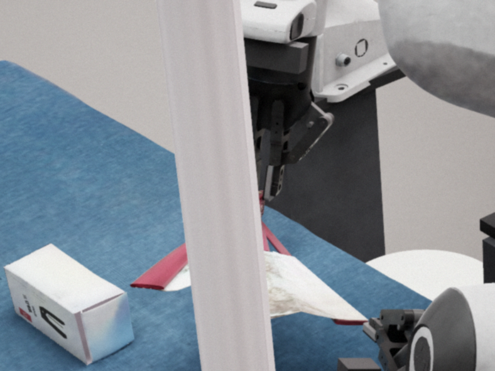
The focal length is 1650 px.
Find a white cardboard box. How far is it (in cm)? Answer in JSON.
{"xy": [88, 317], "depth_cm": 156.3}
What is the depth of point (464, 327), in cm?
105.5
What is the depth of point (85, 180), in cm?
189.6
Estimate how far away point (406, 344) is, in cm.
130.8
